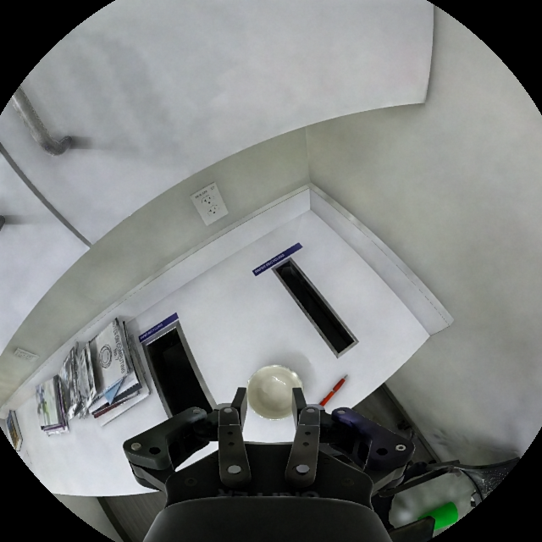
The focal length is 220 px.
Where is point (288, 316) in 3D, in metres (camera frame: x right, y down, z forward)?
(0.047, 0.122, 0.569)

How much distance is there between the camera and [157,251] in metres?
0.56

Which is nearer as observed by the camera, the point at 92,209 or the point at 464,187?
the point at 92,209

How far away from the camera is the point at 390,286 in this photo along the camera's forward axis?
54.7cm

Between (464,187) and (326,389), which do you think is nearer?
(464,187)

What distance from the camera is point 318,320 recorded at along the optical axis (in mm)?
1185

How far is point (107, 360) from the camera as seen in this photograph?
0.50 meters

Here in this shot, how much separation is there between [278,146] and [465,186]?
0.46 m

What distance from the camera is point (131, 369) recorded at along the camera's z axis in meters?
0.49

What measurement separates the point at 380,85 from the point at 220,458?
1.042ft

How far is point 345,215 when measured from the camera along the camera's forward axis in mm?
580

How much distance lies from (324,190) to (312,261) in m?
0.23

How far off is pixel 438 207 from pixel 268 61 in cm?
37.0

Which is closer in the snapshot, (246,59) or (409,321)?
(246,59)

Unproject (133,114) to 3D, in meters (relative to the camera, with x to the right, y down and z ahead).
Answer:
(-0.083, -0.094, 0.086)

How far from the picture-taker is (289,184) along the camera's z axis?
0.65 metres

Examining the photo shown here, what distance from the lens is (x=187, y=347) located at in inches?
22.28
